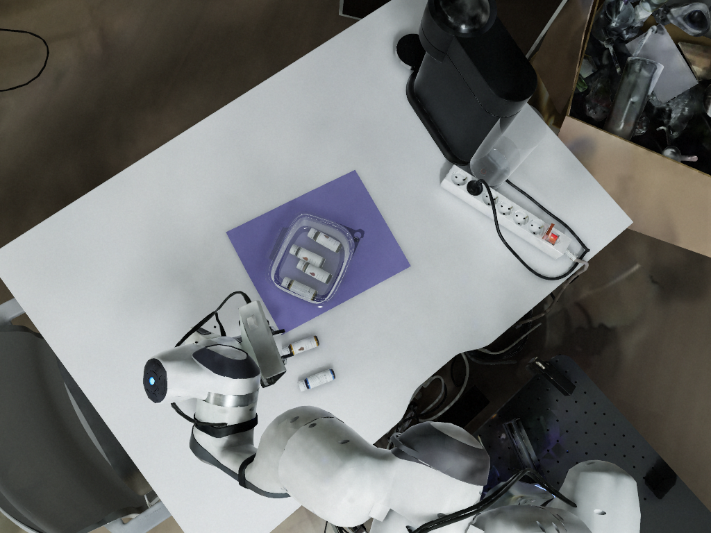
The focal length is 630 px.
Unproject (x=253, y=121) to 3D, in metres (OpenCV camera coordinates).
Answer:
(-0.238, -0.337, 1.452)

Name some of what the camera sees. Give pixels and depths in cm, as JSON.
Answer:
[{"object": "clear container", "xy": [316, 271], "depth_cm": 131.6}, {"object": "black power cable", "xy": [540, 276], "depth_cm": 142.6}, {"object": "black appliance", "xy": [468, 105], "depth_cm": 130.7}, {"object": "white power strip", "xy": [540, 239], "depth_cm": 141.6}]

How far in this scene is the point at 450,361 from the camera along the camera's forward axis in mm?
2124

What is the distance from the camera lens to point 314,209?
4.640 feet

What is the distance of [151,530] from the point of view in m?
1.89

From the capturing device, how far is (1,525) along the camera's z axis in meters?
1.85

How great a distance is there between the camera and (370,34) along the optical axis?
1544 mm

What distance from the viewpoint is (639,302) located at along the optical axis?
2.26 m

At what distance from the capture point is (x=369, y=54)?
153.0 centimetres

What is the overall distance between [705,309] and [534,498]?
1.55m

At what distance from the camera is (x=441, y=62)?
1313 millimetres

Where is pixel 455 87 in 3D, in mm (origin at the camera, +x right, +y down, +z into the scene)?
(211, -376, 1316)

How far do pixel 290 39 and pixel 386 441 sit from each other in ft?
4.92

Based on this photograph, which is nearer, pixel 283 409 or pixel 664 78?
pixel 283 409

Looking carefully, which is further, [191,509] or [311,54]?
[311,54]

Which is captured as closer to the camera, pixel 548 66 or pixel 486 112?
pixel 486 112

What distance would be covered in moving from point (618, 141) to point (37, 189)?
1858mm

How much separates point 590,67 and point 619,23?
157 mm
